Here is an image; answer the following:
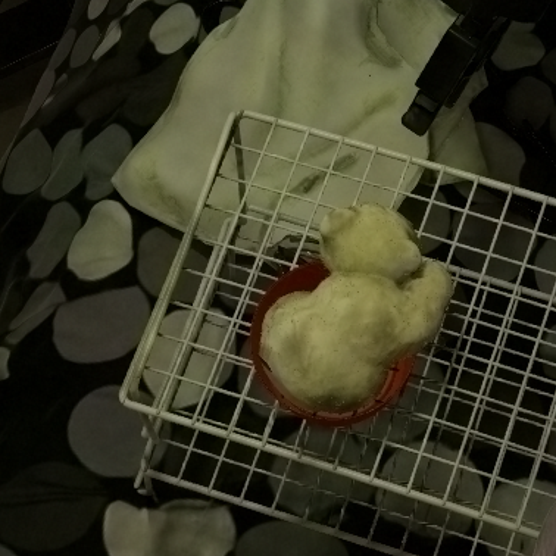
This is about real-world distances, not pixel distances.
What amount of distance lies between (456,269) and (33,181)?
0.552 metres

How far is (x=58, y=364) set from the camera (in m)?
1.804

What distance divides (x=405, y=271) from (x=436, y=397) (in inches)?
16.57

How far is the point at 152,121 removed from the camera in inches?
73.38

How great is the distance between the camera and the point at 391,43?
180.3 centimetres

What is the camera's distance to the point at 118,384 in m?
1.787

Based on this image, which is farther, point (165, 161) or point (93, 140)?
point (93, 140)

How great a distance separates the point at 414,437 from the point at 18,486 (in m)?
0.361

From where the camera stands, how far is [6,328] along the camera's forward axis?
190.0 cm

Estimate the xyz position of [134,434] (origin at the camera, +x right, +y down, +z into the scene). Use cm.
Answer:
(-13.1, 14.3, 178.5)

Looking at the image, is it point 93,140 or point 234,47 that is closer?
point 234,47

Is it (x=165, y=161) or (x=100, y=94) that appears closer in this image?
(x=165, y=161)

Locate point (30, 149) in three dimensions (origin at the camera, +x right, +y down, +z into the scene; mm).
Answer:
(-257, -133, 2009)

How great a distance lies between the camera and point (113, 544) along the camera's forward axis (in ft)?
5.643

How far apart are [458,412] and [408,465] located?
0.065 meters

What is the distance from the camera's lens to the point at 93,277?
1.826 meters

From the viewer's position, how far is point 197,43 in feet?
6.148
